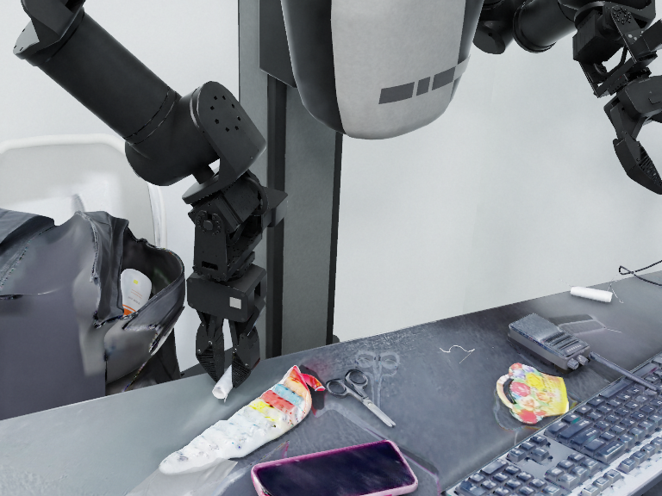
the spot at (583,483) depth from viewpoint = 1.22 meters
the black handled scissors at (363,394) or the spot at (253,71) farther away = The spot at (253,71)
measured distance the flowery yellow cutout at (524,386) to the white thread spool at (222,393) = 0.39 meters
